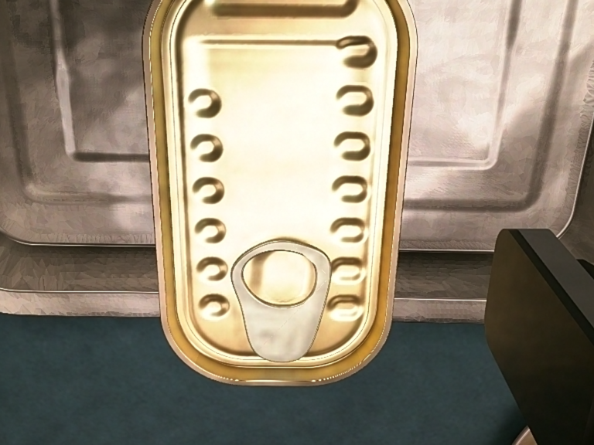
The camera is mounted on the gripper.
[request] Work out which of pixel (45, 164) and the meat tin at pixel (300, 147) is closer to the camera.
a: pixel (45, 164)
b: the meat tin at pixel (300, 147)
[reply] b
[request] Work out which of pixel (395, 223) and pixel (517, 27) is closer to the camera.
a: pixel (395, 223)
b: pixel (517, 27)
[reply] a
[request] Give the depth of pixel (80, 73) relative to the camera.
a: 152 centimetres
b: 22 centimetres
c: 80 centimetres
d: 42 centimetres
[reply] b
[request] How far from pixel (517, 27) is the meat tin at pixel (300, 147)?
a: 6 centimetres
b: 22 centimetres
c: 11 centimetres
[reply] c
[request] Depth estimate for pixel (124, 309), please.
a: 54 centimetres
b: 24 centimetres
[reply] b
[request] Estimate the distance from the camera to pixel (89, 66).
a: 80 centimetres
b: 42 centimetres
c: 12 centimetres
d: 22 centimetres
[reply] d
